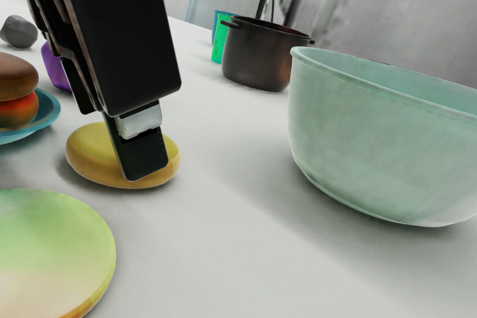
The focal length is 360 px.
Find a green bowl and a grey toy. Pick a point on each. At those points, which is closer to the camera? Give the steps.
Green bowl: at (428, 165), depth ~ 18.0 cm
Grey toy: at (19, 36), depth ~ 40.4 cm
Comparison: 18.0 < 40.4
Closer: green bowl
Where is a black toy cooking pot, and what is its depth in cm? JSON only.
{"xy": [253, 44], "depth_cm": 47.1}
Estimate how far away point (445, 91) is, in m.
0.287
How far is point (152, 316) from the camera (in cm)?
12.2
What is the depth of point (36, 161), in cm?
19.8
